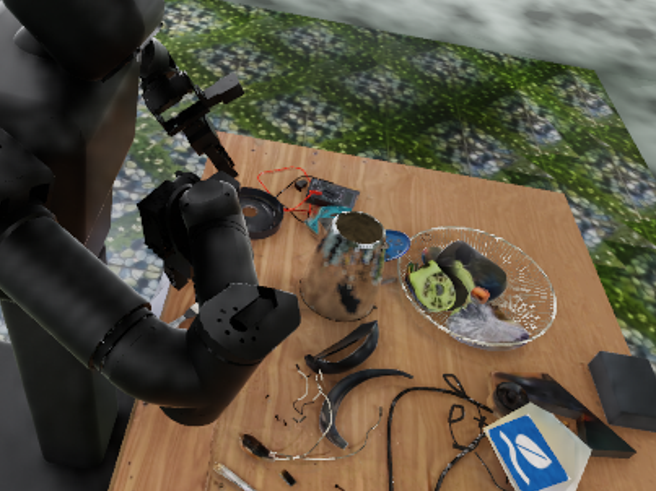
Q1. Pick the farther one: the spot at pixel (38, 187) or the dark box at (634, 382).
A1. dark box at (634, 382)

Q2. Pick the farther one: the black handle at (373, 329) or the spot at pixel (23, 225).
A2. black handle at (373, 329)

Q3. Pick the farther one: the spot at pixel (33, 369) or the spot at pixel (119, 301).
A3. spot at pixel (33, 369)

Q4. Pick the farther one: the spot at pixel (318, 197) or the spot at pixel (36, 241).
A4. spot at pixel (318, 197)

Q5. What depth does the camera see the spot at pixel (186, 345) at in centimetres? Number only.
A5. 53.6

